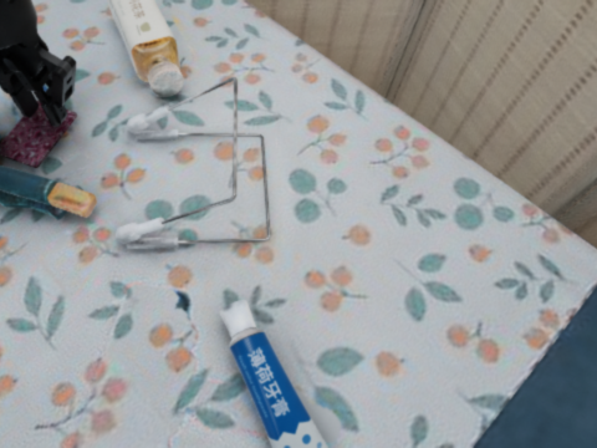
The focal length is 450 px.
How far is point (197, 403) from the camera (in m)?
0.402
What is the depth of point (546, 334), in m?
0.440
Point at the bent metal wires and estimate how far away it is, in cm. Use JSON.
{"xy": [139, 123], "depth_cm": 52.3}
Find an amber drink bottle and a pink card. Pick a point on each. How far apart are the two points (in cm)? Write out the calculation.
Amber drink bottle: at (161, 42), depth ~ 54.9 cm
Pink card: at (41, 133), depth ~ 53.5 cm
Difference across the image ~ 17.8 cm
Depth difference = 54.9 - 53.5 = 1.4 cm
Straight-line distance = sqrt(difference across the image**2 + depth difference**2) = sqrt(17.8**2 + 1.4**2) = 17.9 cm
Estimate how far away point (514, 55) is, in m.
0.688
